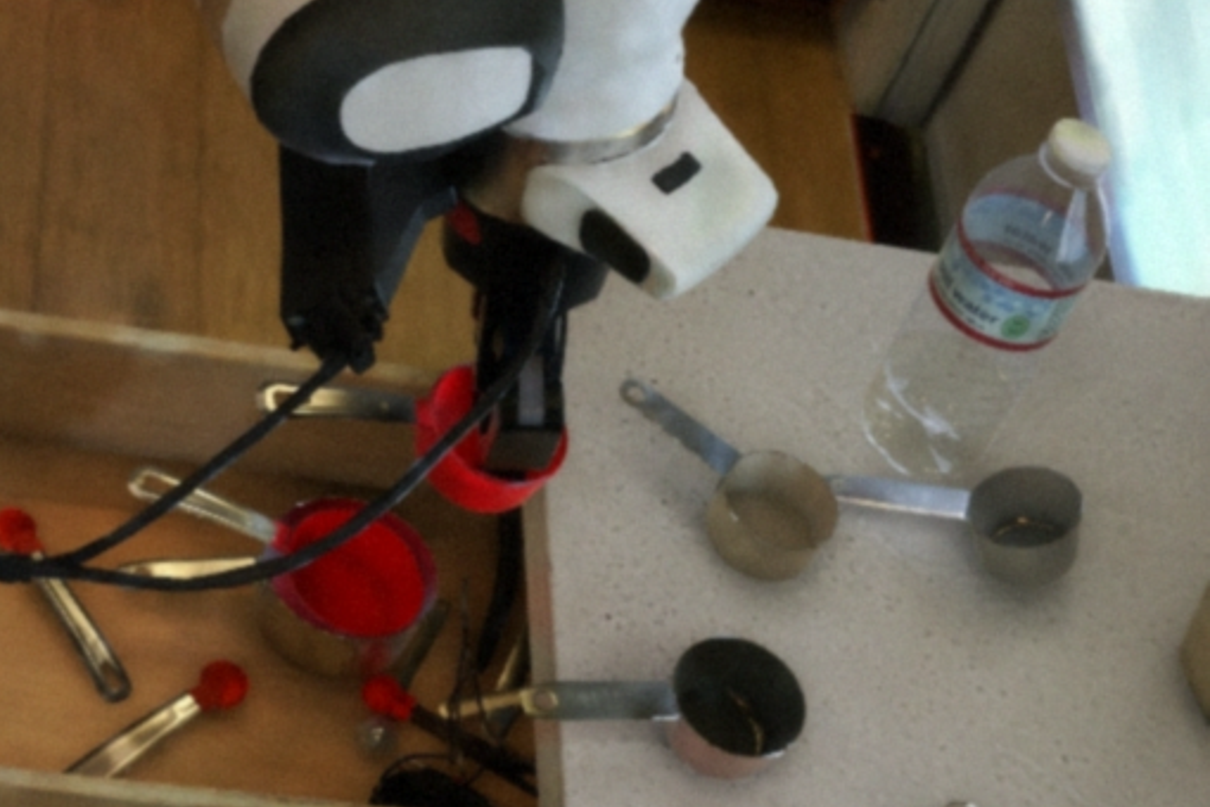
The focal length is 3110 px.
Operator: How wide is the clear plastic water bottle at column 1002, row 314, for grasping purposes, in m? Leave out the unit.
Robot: 0.06
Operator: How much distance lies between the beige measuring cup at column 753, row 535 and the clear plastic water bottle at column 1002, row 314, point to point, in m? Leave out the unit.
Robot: 0.15
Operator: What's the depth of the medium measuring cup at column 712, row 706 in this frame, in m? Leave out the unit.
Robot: 1.36
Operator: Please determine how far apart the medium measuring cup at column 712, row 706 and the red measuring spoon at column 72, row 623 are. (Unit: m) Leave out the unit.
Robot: 0.32
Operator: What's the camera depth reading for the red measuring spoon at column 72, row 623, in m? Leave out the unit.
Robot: 1.47
